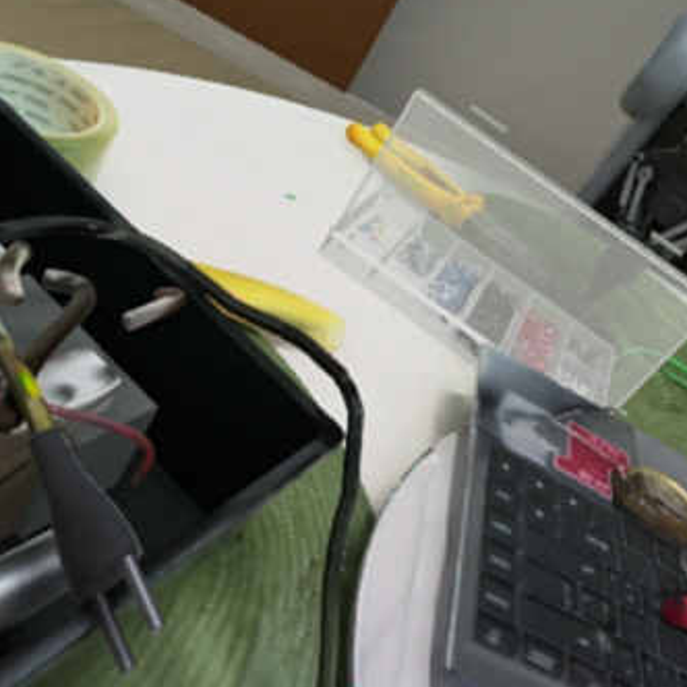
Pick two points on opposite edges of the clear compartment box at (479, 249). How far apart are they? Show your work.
Actual span ~ 20.8 cm
Edge pixels: (368, 171), (653, 373)
Apparent span = sqrt((653 - 368)**2 + (373 - 171)**2) = 349 px
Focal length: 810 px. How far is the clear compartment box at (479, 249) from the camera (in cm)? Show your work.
Depth = focal length * actual span / apparent span = 810 * 20.8 / 349 = 48.3 cm
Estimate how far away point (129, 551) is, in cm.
18.4
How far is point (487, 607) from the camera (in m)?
0.320
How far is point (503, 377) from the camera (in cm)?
45.2
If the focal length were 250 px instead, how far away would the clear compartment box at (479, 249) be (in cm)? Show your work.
Depth = focal length * actual span / apparent span = 250 * 20.8 / 349 = 14.9 cm
